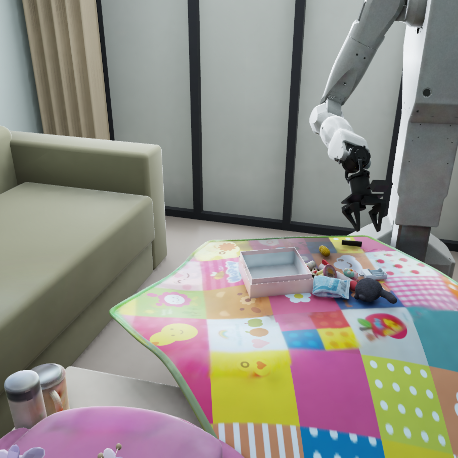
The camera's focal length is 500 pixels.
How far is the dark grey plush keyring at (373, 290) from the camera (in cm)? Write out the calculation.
Real span ≈ 10.8 cm
Endpoints: (354, 288), (391, 292)
Apparent span = sqrt((391 - 354)^2 + (292 - 288)^2) = 37 px
Depth = focal length * real span / apparent span = 500 * 10.8 / 37 = 145.9 cm
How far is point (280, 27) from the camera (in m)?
2.771
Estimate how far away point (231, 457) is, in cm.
105.9
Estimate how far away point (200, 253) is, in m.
1.833
